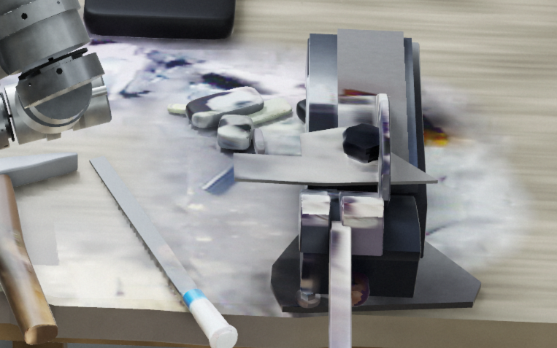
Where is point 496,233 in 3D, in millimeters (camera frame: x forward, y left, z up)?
(2735, -234, -64)

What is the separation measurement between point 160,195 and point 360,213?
318mm

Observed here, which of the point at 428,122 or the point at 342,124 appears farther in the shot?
the point at 428,122

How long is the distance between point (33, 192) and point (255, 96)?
289mm

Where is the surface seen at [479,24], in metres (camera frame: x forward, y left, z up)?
(3.055, -0.242, 0.180)

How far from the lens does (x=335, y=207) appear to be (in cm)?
260.5

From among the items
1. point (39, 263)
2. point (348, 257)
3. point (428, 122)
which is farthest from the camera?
point (428, 122)

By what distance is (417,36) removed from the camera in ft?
9.938

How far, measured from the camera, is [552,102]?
293.2 centimetres

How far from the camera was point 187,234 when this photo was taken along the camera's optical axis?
8.895 ft

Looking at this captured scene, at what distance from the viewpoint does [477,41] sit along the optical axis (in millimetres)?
3025

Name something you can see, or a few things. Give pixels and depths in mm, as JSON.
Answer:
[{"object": "small rounded block", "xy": [234, 130], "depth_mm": 2823}, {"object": "rounded oblong block", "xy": [250, 98], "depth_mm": 2879}, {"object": "black rule cutter", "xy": [347, 68], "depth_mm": 2798}, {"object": "brown wooden handled hammer", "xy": [6, 257], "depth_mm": 2629}]

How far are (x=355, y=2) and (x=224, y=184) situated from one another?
1.310 feet

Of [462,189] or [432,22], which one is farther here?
[432,22]

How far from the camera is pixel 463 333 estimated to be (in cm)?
264.2

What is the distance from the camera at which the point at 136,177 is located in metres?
2.787

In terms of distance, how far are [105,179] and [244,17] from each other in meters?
0.364

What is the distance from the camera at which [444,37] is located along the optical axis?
3029 mm
